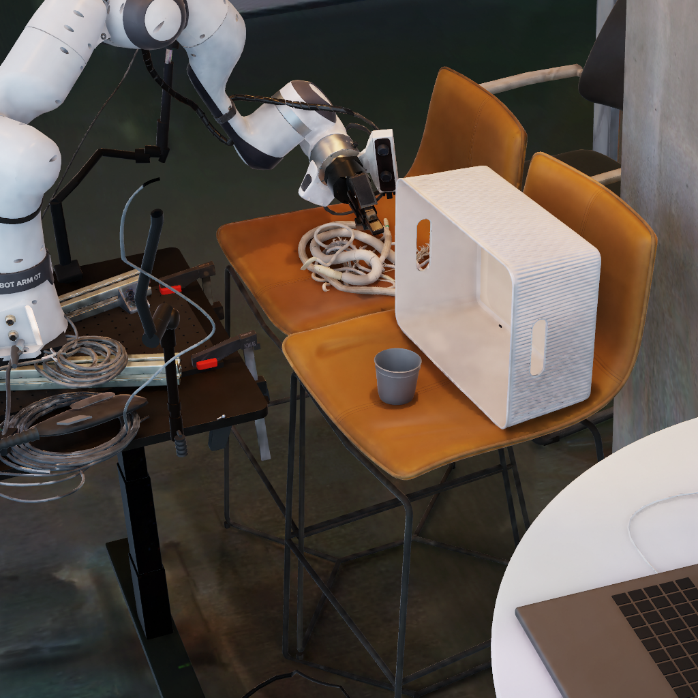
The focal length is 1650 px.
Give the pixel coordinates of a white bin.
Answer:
(525, 310)

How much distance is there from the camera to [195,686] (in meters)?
3.033

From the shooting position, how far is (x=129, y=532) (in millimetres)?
3058

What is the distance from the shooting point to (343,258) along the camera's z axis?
3066mm

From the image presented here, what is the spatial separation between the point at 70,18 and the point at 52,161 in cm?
23.7

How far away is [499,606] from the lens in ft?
5.767

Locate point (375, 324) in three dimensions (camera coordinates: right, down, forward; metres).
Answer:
(0.045, -0.042, 2.854)

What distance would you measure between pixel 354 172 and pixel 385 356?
376mm

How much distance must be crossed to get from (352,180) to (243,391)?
0.430m

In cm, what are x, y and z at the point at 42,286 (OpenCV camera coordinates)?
(-50.0, -10.2, 269.5)

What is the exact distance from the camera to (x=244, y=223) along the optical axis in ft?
10.507

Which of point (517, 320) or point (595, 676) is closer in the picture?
point (595, 676)

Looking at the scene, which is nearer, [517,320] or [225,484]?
[517,320]

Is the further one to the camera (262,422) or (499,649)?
(262,422)

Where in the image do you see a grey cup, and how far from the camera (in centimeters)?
(390, 381), 266.8 centimeters

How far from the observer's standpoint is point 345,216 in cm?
323.2

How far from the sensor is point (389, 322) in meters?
2.863

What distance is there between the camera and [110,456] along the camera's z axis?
2.561 m

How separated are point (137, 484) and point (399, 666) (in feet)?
1.976

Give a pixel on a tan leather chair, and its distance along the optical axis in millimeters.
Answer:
[340, 375], 2764 millimeters

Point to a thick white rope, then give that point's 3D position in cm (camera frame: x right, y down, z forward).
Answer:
[375, 277], at (4.8, -13.2, 301.9)
